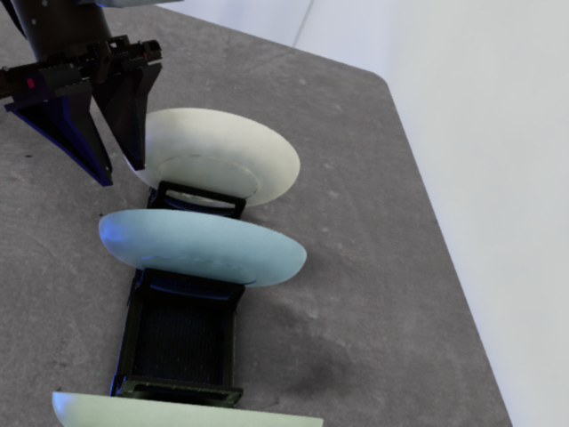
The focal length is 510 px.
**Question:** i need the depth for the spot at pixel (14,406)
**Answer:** About 443 mm.

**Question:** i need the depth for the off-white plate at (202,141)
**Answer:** About 497 mm.

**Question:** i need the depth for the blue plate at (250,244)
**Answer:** About 419 mm.

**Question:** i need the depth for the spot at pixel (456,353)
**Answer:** About 663 mm.

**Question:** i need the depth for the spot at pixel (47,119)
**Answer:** About 375 mm.

